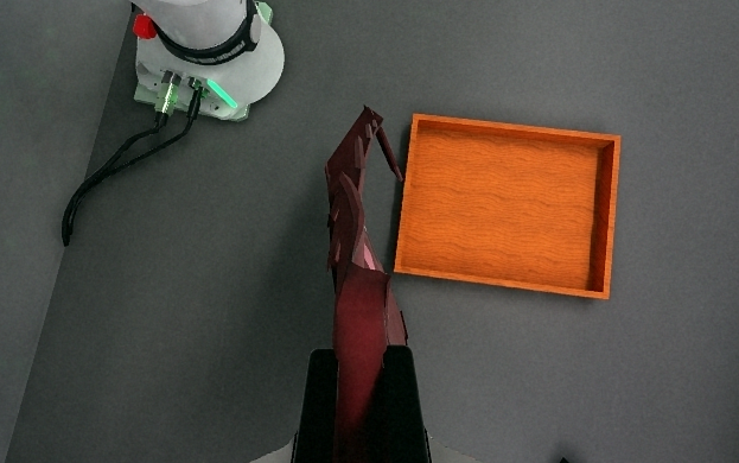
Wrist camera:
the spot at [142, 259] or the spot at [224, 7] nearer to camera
spot at [224, 7]
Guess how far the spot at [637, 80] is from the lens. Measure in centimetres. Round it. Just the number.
69
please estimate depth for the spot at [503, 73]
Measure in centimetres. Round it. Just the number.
70
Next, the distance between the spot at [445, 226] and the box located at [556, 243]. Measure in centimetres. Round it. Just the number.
16
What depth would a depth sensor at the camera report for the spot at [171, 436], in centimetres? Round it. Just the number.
66
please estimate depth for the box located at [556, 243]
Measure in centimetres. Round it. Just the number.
67
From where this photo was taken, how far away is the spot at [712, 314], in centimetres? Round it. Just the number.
66
